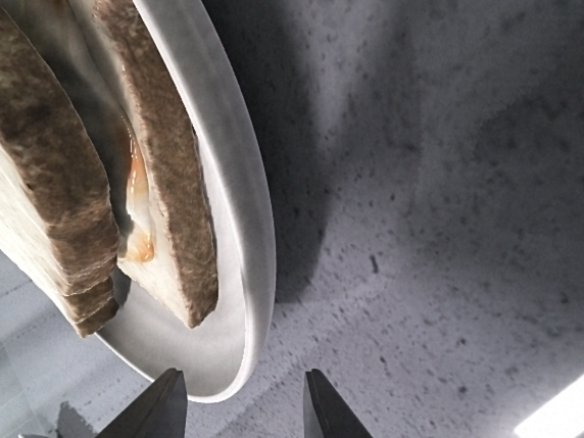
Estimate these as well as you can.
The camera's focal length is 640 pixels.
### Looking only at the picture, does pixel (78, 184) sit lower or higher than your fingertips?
Higher

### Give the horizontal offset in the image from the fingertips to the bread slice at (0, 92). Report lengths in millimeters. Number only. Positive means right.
-49

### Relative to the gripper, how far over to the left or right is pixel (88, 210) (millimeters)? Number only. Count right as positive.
-39

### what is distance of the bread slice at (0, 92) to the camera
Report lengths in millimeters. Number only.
128

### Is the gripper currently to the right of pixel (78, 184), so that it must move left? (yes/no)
Yes

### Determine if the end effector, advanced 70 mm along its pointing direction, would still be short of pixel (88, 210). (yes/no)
No

